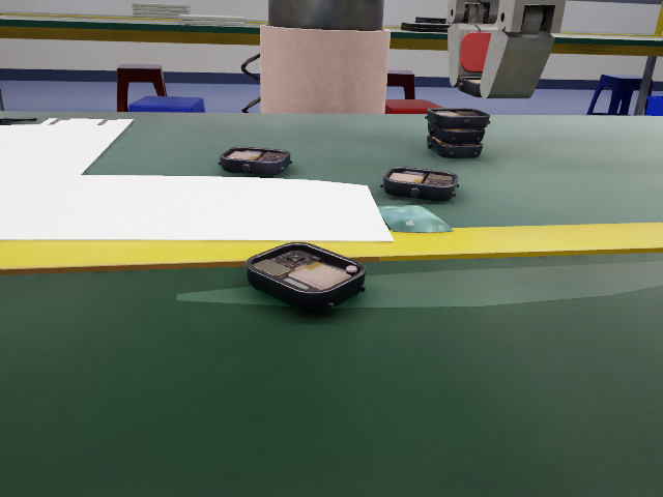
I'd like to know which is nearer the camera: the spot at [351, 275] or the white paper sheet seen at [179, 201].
The spot at [351, 275].
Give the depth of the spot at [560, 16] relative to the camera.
375 mm.
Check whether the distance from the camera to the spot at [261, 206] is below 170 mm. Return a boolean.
False
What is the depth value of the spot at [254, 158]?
388 mm.
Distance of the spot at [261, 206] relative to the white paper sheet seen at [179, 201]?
45 mm.
